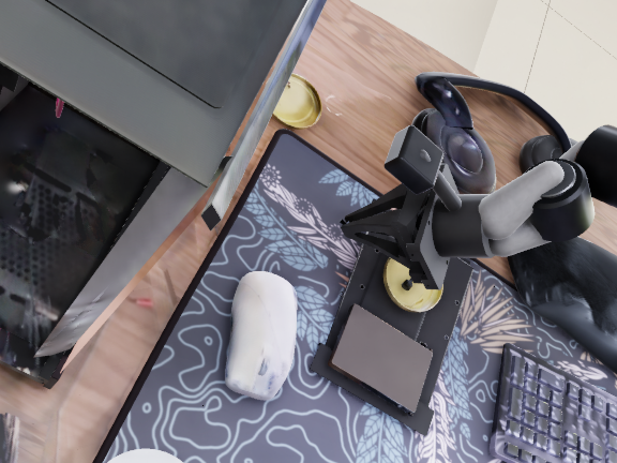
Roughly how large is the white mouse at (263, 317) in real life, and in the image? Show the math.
Physical span ≈ 11.7 cm
Edges: (255, 398), (269, 272)
Apparent span = sqrt((269 - 255)^2 + (398 - 272)^2) = 127 px
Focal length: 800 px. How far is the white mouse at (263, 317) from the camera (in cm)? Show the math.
Depth = focal length * physical span / apparent span = 800 * 11.7 / 127 = 73.7 cm
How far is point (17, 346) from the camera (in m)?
0.614
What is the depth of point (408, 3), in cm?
230.2
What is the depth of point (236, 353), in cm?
70.6
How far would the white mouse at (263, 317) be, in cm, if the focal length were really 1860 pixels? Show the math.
Depth = focal length * physical span / apparent span = 1860 * 11.7 / 127 = 171.4 cm
